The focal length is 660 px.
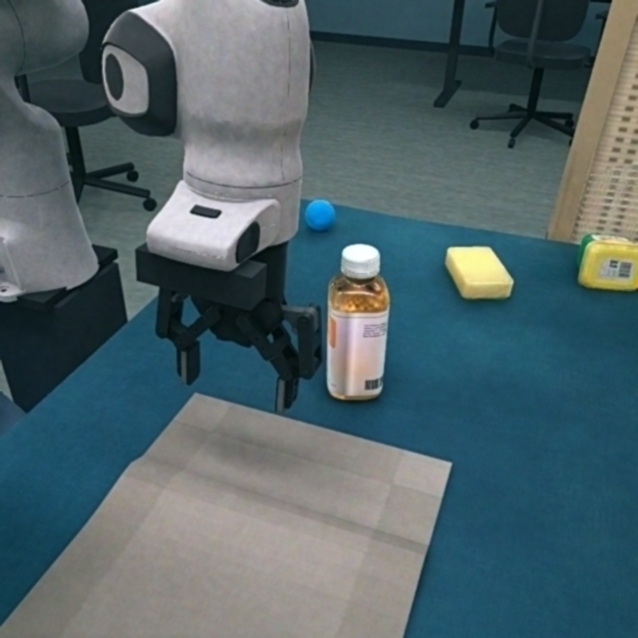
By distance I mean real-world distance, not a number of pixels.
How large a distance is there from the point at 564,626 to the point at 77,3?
0.876 meters

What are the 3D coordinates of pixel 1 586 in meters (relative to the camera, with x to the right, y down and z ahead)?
(-0.266, 0.224, 0.552)

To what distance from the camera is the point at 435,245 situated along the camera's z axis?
3.575 ft

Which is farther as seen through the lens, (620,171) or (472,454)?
(620,171)

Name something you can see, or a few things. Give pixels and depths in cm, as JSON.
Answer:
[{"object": "yellow block", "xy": [472, 271], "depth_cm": 95.4}, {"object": "juice bottle", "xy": [348, 307], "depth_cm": 68.2}, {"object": "blue ball", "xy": [315, 211], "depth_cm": 109.7}]

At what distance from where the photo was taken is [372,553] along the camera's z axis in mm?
574

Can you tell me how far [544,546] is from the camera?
0.596 metres

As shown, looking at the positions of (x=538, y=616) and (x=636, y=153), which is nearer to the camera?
(x=538, y=616)

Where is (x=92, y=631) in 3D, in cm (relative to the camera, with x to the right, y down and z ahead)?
(-17.8, 24.5, 51.8)

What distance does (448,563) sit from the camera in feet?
1.900

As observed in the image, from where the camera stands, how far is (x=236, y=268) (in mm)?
450

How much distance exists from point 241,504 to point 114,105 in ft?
1.196

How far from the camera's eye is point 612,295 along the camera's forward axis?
3.174 feet

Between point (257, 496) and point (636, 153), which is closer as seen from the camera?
point (257, 496)

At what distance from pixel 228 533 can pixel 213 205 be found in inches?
11.97

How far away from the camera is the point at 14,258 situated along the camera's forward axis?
2.917 feet

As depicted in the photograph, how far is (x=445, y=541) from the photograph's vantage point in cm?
59.8

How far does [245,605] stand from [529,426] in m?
0.368
